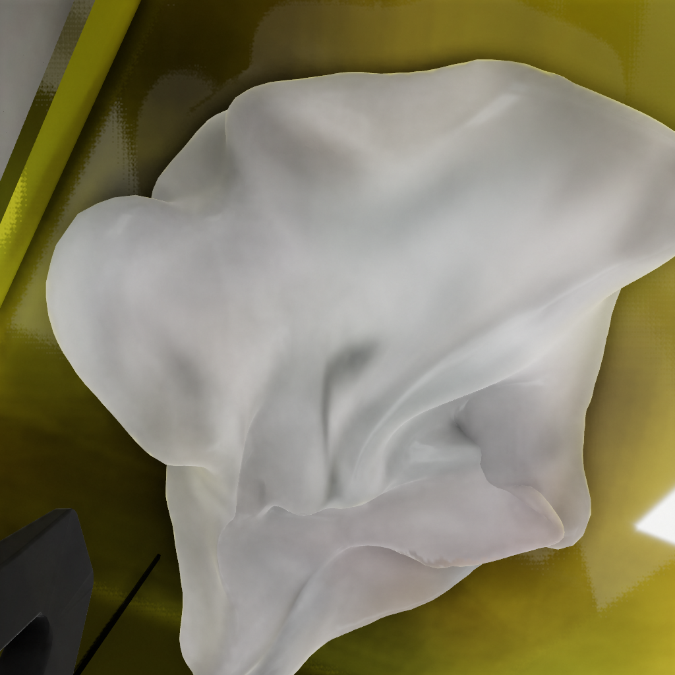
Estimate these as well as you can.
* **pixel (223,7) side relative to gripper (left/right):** left
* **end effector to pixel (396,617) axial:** 1.7 inches
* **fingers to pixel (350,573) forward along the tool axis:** 1.0 inches
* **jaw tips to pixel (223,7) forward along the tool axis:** 0.9 inches
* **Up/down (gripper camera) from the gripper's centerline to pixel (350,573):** down
